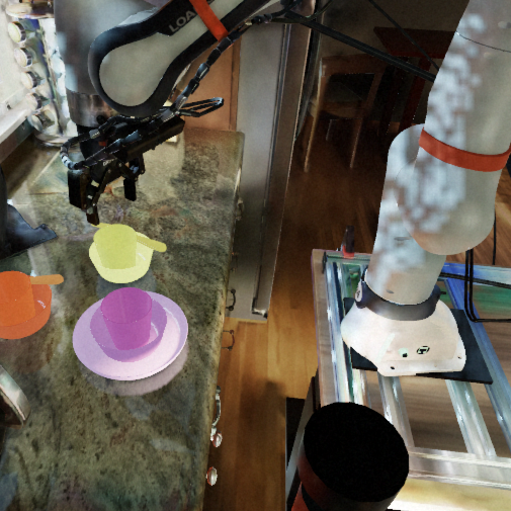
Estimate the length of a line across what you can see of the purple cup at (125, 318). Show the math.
Physical span ≈ 7.0 cm
Edges: (103, 318), (150, 318)
Apparent span = 150 - 103 = 47 px
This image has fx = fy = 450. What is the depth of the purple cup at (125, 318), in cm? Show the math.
Distance from the camera = focal length · physical span / apparent span = 450 · 7.0 / 47 = 67.0 cm
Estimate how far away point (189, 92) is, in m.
0.457
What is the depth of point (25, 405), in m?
0.553
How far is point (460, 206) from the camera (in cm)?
53.6
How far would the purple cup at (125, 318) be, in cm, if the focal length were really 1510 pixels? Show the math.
Distance from the camera = focal length · physical span / apparent span = 1510 · 7.0 / 47 = 224.9 cm
